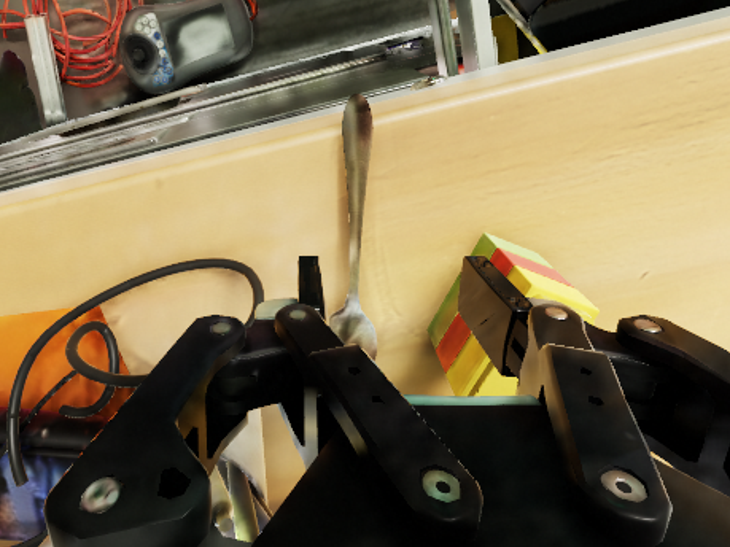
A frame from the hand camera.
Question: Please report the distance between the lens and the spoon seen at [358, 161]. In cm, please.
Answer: 23.7 cm

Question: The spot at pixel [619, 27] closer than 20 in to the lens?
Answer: Yes

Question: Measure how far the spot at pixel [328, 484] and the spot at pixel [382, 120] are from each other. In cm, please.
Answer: 18.8 cm

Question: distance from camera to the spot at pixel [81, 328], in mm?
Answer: 244 mm

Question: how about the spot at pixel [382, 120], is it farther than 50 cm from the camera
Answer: No

